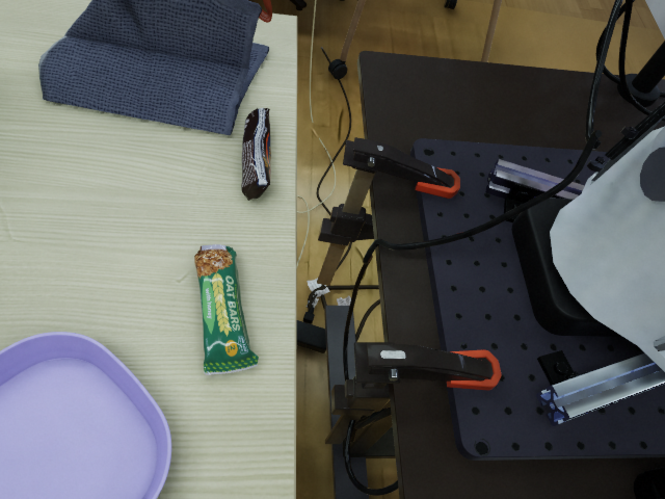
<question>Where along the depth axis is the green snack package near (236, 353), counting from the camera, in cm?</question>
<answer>46.7</answer>
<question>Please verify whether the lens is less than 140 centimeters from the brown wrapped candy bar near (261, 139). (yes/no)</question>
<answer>Yes.</answer>
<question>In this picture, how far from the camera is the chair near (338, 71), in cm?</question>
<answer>172.4</answer>
